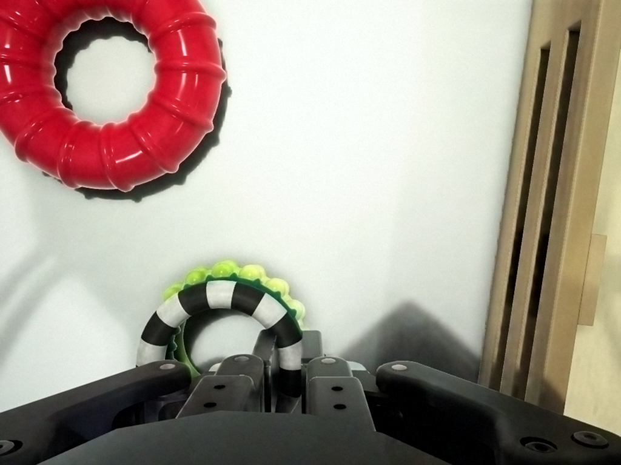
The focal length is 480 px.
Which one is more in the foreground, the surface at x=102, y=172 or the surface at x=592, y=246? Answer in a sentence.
It looks like the surface at x=592, y=246 is nearer.
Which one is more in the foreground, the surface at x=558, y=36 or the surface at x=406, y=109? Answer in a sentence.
It looks like the surface at x=558, y=36 is nearer.
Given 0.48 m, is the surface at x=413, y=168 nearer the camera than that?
yes
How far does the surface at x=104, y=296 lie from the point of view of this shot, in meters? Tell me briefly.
Close to 0.209 m.
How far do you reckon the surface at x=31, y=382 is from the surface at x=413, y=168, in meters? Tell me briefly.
roughly 0.193 m
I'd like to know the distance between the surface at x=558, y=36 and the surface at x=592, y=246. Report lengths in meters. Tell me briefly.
~0.079 m
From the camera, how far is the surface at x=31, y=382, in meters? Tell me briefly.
Roughly 0.211 m.
